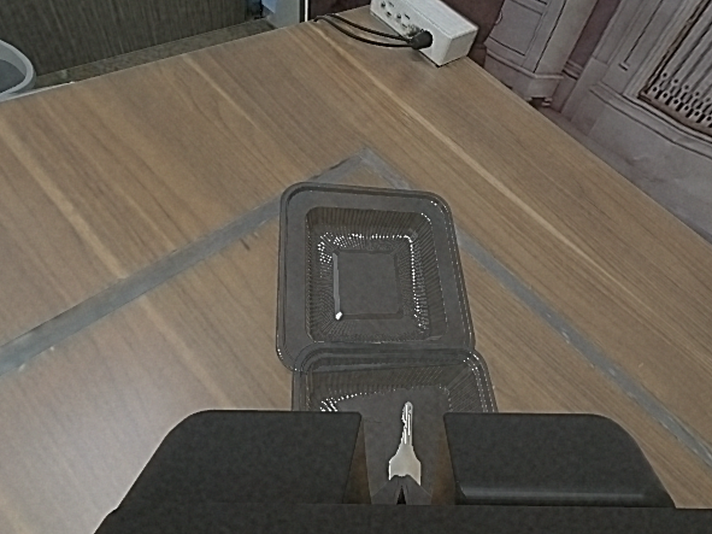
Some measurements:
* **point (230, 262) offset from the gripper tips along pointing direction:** 20.8 cm
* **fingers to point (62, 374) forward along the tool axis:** 11.7 cm
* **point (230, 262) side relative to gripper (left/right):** left
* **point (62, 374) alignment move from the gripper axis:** left: 21.4 cm, down: 4.8 cm
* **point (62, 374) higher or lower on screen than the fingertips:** higher
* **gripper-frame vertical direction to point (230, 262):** down
